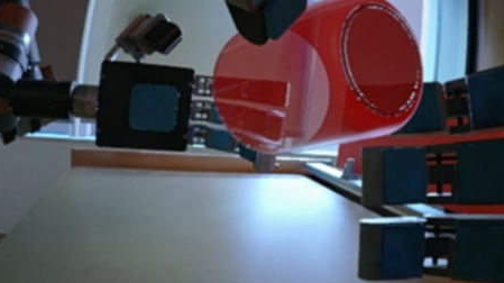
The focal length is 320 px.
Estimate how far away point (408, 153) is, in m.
0.123
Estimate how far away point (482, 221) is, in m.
0.109
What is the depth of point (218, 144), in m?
0.382
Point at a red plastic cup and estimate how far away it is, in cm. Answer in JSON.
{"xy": [336, 72], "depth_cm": 10.0}
